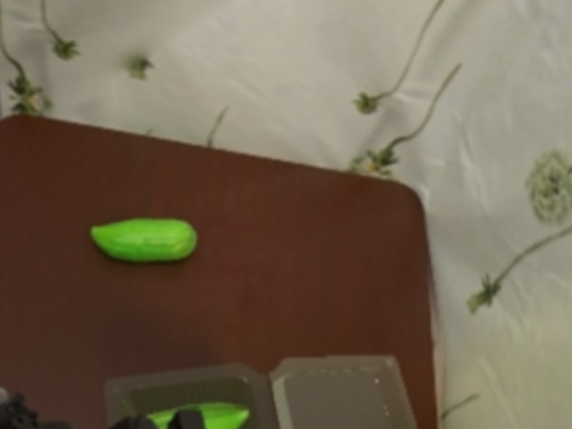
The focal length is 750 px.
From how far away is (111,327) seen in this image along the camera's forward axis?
86.5cm

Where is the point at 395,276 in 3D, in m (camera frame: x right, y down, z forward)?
(0.144, 0.082, 0.997)

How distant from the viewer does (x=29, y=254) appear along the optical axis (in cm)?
88.7

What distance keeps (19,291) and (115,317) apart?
11.6 centimetres

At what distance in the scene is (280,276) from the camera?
95.5cm

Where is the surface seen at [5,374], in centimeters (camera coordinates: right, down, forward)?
(-30.7, 17.5, 80.7)

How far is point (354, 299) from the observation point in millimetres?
964

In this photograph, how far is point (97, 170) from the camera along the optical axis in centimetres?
97.1

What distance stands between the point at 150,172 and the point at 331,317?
1.004 feet

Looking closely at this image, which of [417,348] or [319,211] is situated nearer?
[417,348]

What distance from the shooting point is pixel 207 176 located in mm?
1008

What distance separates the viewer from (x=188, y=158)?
101.6 centimetres

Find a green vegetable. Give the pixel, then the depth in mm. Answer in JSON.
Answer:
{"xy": [174, 244], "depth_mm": 893}

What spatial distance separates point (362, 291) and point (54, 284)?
387mm

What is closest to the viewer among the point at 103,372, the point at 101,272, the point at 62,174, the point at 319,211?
the point at 103,372

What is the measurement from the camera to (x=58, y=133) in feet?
3.234

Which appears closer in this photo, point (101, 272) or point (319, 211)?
point (101, 272)

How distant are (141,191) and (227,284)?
171 millimetres
